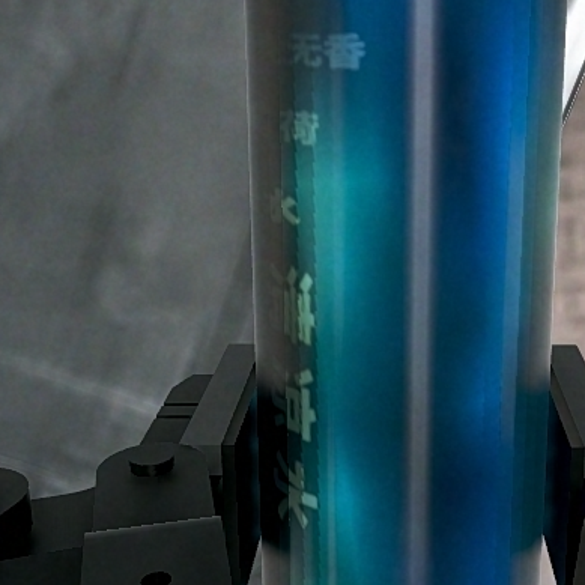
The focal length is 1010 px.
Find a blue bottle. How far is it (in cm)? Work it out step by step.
Position in the image: (385, 423)
Endpoints: (253, 278), (554, 278)
Apparent size = 554 - 253 = 301 px
True size ≈ 3.7 cm
Distance from the camera = focal length × true size / apparent size = 1010 × 3.7 / 301 = 12.4 cm
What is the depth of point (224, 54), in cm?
23.2
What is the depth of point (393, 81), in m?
0.109
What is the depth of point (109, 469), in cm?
11.2
